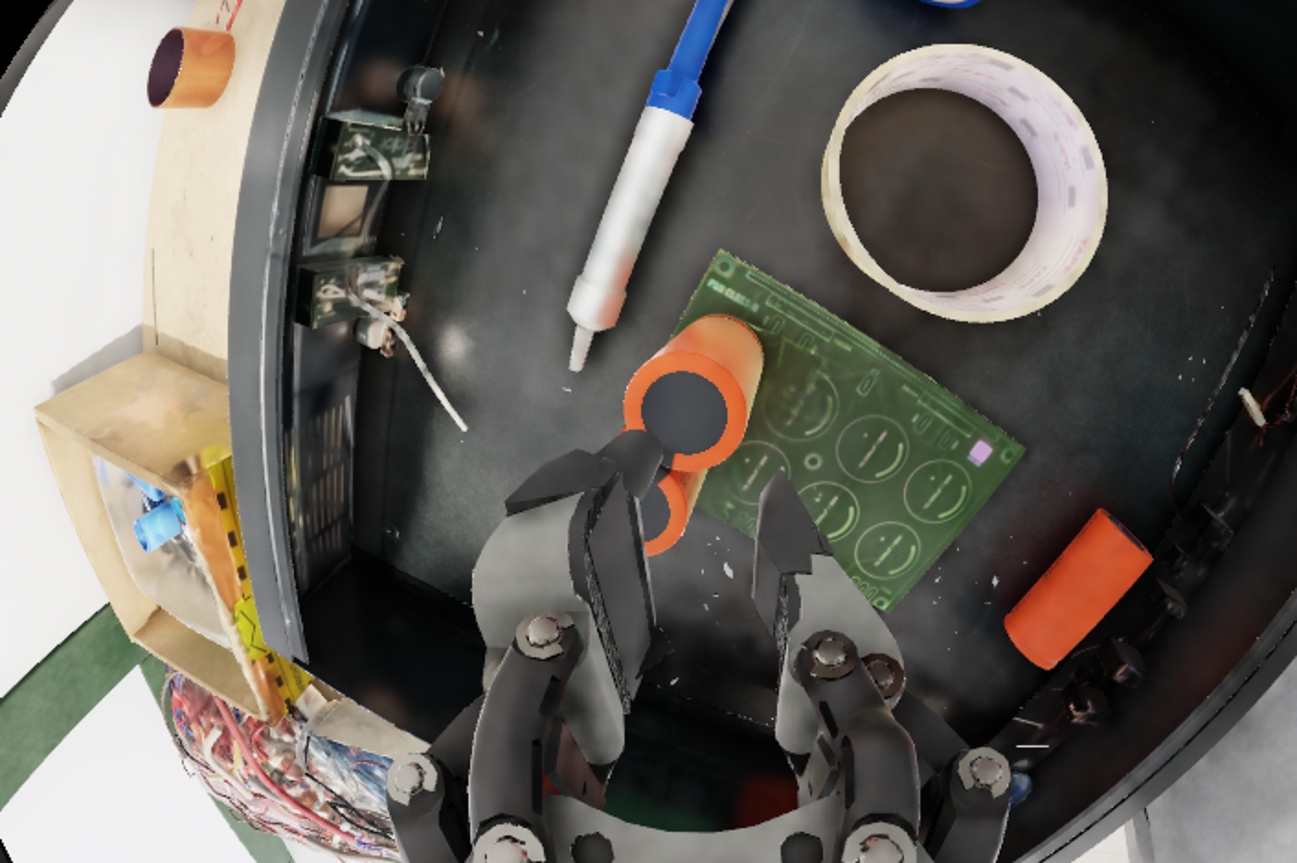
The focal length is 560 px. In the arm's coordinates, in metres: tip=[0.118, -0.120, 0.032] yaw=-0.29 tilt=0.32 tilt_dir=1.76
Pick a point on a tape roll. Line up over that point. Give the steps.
Tape roll: at (1042, 101)
Spot straight below the gripper: (725, 454)
Gap right in the picture ~ 0.099 m
Gap up in the picture ~ 0.112 m
Picture right, in the arm's axes = (cos(yaw), sin(yaw)) = (cos(-0.29), sin(-0.29)) = (0.958, -0.286)
Picture up, in the arm's axes = (-sin(yaw), cos(yaw)) = (0.286, 0.958)
Move = gap right * picture right + gap up * picture up = 0.099 * (0.958, -0.286) + 0.112 * (0.286, 0.958) = (0.127, 0.079) m
New position = tip + move = (0.118, -0.120) + (0.127, 0.079) = (0.245, -0.041) m
Distance to move = sqrt(0.127**2 + 0.079**2) = 0.150 m
Lined up before moving (within 0.02 m)? 0.150 >= 0.02, so no
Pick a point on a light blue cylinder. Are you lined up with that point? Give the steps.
Light blue cylinder: at (151, 526)
Spot straight below the gripper: (725, 454)
Gap right in the picture ~ -0.419 m
Gap up in the picture ~ -0.067 m
Picture right, in the arm's axes = (cos(yaw), sin(yaw)) = (cos(-0.29), sin(-0.29)) = (0.958, -0.286)
Picture up, in the arm's axes = (-sin(yaw), cos(yaw)) = (0.286, 0.958)
Move = gap right * picture right + gap up * picture up = -0.419 * (0.958, -0.286) + (-0.067) * (0.286, 0.958) = (-0.421, 0.056) m
New position = tip + move = (0.118, -0.120) + (-0.421, 0.056) = (-0.303, -0.064) m
Distance to move = sqrt((-0.421)**2 + 0.056**2) = 0.425 m
Lined up (within 0.02 m)? 0.425 >= 0.02, so no
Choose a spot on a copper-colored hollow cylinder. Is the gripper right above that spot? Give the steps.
Copper-colored hollow cylinder: at (214, 87)
Spot straight below the gripper: (725, 454)
Gap right in the picture ~ -0.304 m
Gap up in the picture ~ 0.207 m
Picture right, in the arm's axes = (cos(yaw), sin(yaw)) = (cos(-0.29), sin(-0.29)) = (0.958, -0.286)
Picture up, in the arm's axes = (-sin(yaw), cos(yaw)) = (0.286, 0.958)
Move = gap right * picture right + gap up * picture up = -0.304 * (0.958, -0.286) + 0.207 * (0.286, 0.958) = (-0.232, 0.285) m
New position = tip + move = (0.118, -0.120) + (-0.232, 0.285) = (-0.114, 0.165) m
Distance to move = sqrt((-0.232)**2 + 0.285**2) = 0.367 m
Lined up (within 0.02 m)? 0.367 >= 0.02, so no
